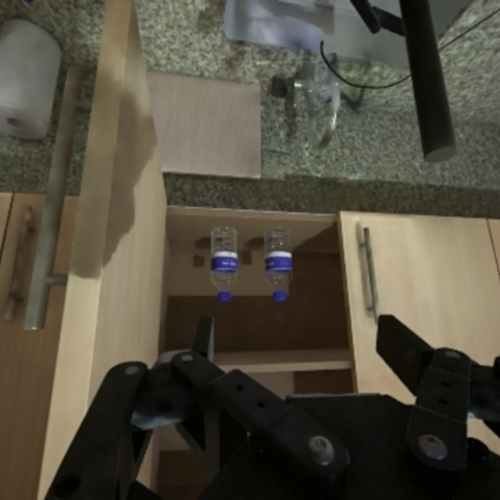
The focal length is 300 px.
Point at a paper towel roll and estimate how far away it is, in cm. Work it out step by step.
Location: (18, 45)
Edges: (11, 134), (38, 26)
Span in pixels = sqrt((38 - 11)^2 + (134 - 26)^2) = 111 px
Physical span ≈ 31.7 cm
Distance = focal length * physical span / span in pixels = 300 * 31.7 / 111 = 85.7 cm
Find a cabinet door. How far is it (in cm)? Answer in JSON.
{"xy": [111, 297], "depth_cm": 20.6}
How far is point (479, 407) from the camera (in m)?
0.11
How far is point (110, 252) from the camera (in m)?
0.20
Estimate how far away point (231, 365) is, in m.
0.59
